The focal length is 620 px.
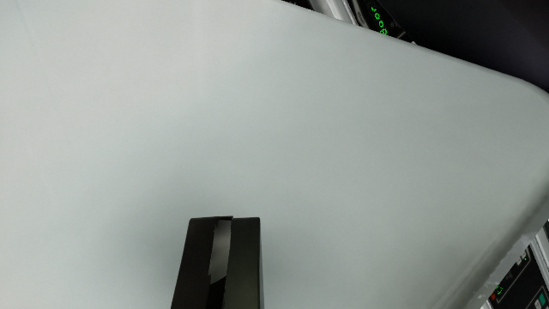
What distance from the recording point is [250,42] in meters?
0.207

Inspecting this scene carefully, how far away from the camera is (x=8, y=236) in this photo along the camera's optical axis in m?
0.166

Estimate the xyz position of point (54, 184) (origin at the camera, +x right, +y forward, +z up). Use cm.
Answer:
(-6.3, 17.7, -0.9)

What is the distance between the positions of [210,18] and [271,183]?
0.287 feet

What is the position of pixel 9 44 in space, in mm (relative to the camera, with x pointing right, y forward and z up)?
(-103, 240, 43)

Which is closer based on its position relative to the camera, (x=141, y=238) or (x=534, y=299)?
(x=141, y=238)

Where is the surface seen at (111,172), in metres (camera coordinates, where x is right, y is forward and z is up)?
(-0.046, 0.175, -0.005)

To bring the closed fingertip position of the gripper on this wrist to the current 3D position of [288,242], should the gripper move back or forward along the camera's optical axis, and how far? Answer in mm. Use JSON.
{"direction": "forward", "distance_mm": 48}

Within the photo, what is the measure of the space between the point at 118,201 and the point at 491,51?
0.112m

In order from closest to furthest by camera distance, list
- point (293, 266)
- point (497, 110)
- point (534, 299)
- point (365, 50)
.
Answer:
point (293, 266), point (497, 110), point (365, 50), point (534, 299)

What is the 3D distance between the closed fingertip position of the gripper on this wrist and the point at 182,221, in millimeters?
62

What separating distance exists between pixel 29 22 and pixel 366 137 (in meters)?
0.157

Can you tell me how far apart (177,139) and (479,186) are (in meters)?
0.084

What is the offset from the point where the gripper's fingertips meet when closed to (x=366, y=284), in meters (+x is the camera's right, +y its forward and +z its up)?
(0.027, 0.035, -0.011)

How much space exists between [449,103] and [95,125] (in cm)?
10.6

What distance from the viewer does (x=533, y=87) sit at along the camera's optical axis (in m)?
0.164

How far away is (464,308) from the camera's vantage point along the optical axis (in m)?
0.129

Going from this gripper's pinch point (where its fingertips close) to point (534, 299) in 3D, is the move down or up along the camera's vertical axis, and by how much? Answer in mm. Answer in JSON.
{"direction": "down", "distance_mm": 241}

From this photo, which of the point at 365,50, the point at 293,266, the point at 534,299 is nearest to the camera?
the point at 293,266

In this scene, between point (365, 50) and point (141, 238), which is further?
point (365, 50)

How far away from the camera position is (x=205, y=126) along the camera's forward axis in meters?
0.181

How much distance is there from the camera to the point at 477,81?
170 mm

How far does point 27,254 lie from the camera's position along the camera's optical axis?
16.0cm

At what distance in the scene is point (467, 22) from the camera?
0.177 m

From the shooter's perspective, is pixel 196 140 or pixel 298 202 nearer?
pixel 298 202

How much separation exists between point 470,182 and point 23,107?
14.6 centimetres

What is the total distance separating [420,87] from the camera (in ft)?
0.568
